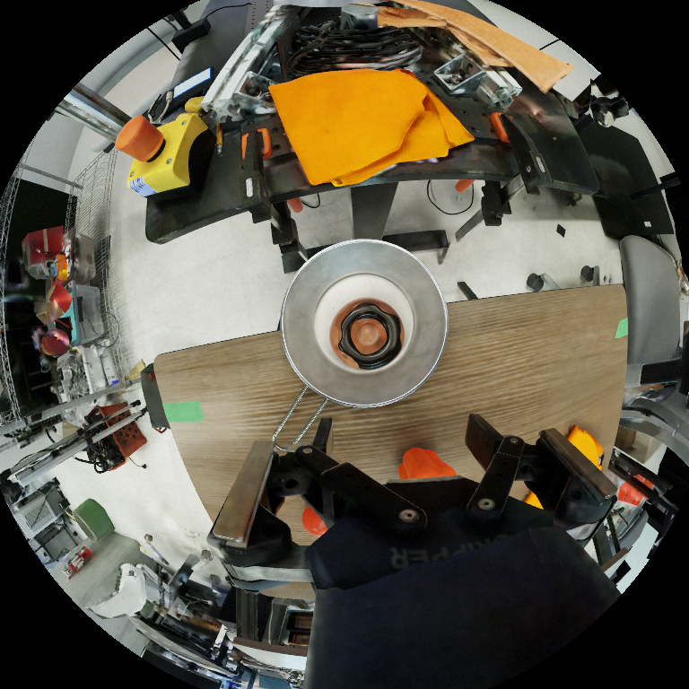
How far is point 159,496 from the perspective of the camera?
1113mm

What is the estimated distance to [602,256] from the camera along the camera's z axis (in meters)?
0.79

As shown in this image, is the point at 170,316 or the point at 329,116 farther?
the point at 170,316

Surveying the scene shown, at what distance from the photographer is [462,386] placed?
0.23 m

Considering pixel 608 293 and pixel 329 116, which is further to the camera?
pixel 608 293

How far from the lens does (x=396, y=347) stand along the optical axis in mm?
195

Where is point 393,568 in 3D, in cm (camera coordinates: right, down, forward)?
(1.3, 5.8, 4.8)

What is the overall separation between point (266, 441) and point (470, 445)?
12.0cm

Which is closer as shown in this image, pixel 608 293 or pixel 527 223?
pixel 608 293

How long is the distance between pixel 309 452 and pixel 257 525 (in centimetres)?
4.7

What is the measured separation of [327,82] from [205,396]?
34.5cm

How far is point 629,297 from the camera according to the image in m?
0.38

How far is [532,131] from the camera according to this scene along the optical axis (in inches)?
7.05

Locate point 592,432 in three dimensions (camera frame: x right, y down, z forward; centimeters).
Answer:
(34.9, 12.4, 22.6)

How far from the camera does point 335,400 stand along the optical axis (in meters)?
0.21

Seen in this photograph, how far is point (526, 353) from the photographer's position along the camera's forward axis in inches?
8.65

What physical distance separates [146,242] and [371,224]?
3.669 feet

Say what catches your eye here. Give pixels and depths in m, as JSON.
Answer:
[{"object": "clamp", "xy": [529, 176], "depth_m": 0.162}, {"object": "orange cloth", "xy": [367, 105], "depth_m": 0.167}, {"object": "yellow emergency stop box", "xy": [187, 150], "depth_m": 0.166}, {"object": "brown toy doughnut", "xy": [358, 346], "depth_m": 0.199}]
